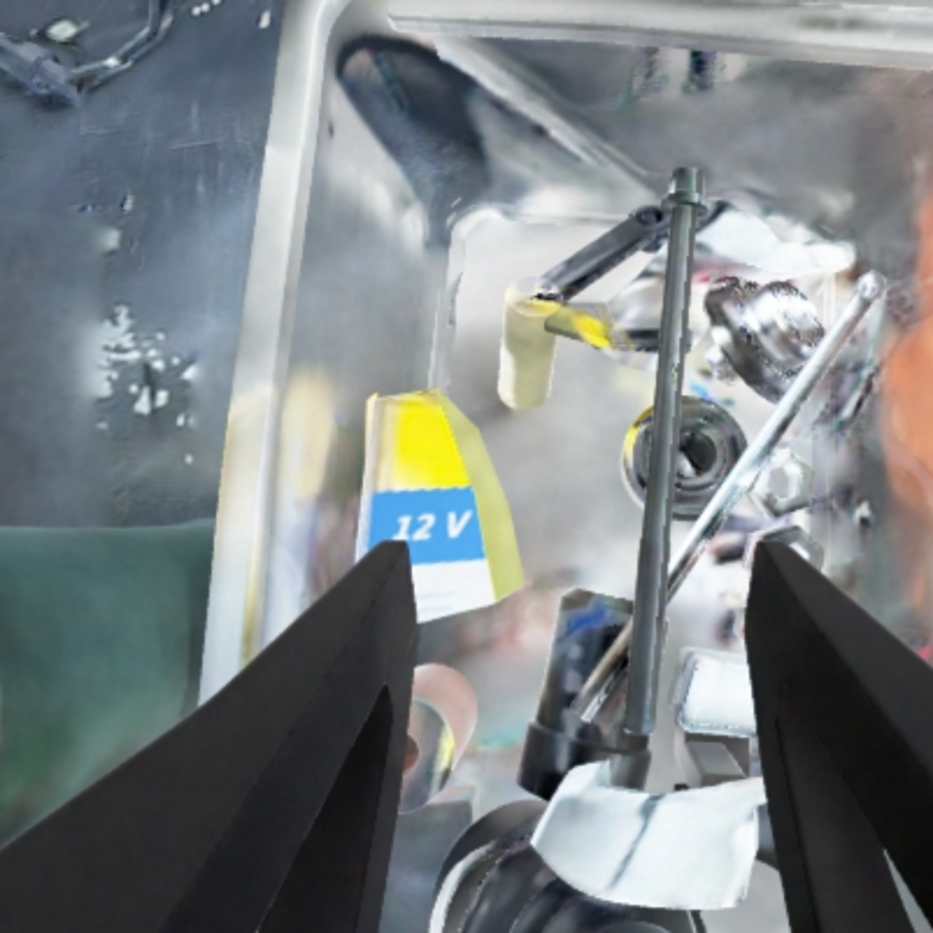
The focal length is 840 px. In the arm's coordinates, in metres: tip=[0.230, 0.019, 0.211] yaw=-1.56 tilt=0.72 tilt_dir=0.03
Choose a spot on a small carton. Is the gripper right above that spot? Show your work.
Small carton: at (473, 554)
Spot straight below the gripper: (577, 547)
Gap right in the image ≈ -0.028 m
Gap up in the image ≈ -0.001 m
Image right, in the arm's axes = (cos(yaw), sin(yaw)) = (cos(-1.56), sin(-1.56)) = (0.011, -1.000)
Image up, in the arm's axes = (-sin(yaw), cos(yaw)) = (1.000, 0.011)
Move = gap right · image right + gap up · image up = -0.028 · (0.011, -1.000) + (-0.001) · (1.000, 0.011) = (-0.001, 0.028) m
Goal = tip + move = (0.230, 0.019) + (-0.001, 0.028) = (0.229, 0.047) m
Distance to move = √((-0.001)² + 0.028²) = 0.028 m
Lined up (within 0.02 m)? 0.028 ≥ 0.02, so no
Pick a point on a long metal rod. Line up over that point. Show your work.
Long metal rod: at (687, 191)
Spot straight below the gripper: (577, 547)
Gap right in the image ≈ 0.034 m
Gap up in the image ≈ 0.111 m
Image right, in the arm's axes = (cos(yaw), sin(yaw)) = (cos(-1.56), sin(-1.56)) = (0.011, -1.000)
Image up, in the arm's axes = (-sin(yaw), cos(yaw)) = (1.000, 0.011)
Move = gap right · image right + gap up · image up = 0.034 · (0.011, -1.000) + 0.111 · (1.000, 0.011) = (0.111, -0.033) m
Goal = tip + move = (0.230, 0.019) + (0.111, -0.033) = (0.341, -0.014) m
Distance to move = √(0.111² + (-0.033)²) = 0.116 m
Lined up already (within 0.02 m)? 0.116 ≥ 0.02, so no
